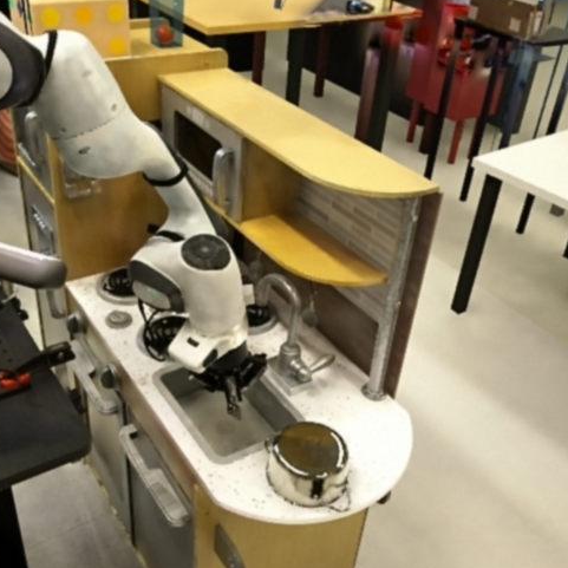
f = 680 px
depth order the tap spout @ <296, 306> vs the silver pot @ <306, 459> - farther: the tap spout
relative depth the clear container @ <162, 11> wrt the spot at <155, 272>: 0.40 metres
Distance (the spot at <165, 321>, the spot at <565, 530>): 1.14 metres
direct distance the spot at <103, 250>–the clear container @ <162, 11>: 0.51 metres
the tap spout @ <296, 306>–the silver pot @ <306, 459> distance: 0.27 metres
